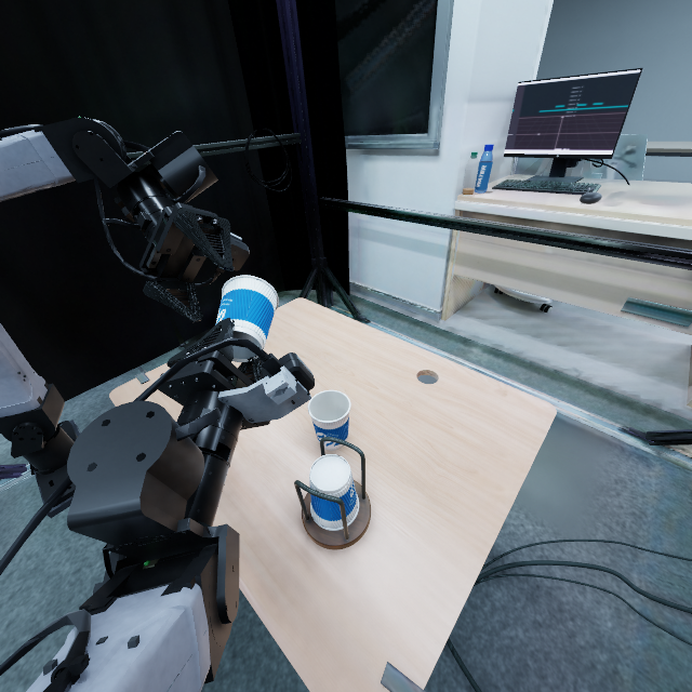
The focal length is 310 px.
Q: If you measured from the camera, would the spot at pixel <172, 666> or the brown round cup holder near <355, 531> be closer?
A: the spot at pixel <172, 666>
Q: Which one is deeper in the image, the paper cup near <241, 293> or the blue bottle near <484, 167>?
A: the blue bottle
Q: What's the front-to-back distance from the spot at pixel <202, 401> to the spot at pixel <498, 249>, relative to the camera?
A: 1283 mm
Q: Can you tell how far the spot at pixel <137, 351> is from the camera?
A: 1769 mm
